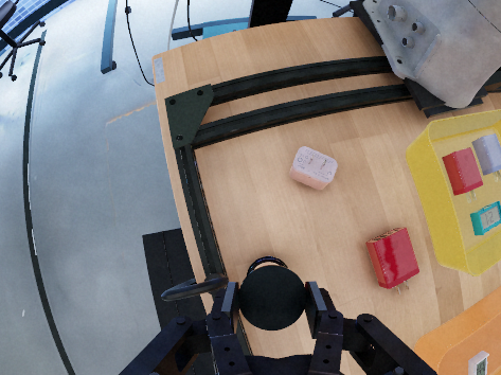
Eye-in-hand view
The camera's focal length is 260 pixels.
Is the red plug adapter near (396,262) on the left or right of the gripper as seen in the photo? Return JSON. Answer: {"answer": "right"}
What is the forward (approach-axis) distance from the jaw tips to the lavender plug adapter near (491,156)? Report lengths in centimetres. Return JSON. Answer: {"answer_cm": 12.9}
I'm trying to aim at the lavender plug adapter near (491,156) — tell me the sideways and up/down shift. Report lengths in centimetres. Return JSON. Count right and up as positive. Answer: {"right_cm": 33.3, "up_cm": 11.1}
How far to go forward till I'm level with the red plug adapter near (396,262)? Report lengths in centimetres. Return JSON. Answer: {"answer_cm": 7.8}
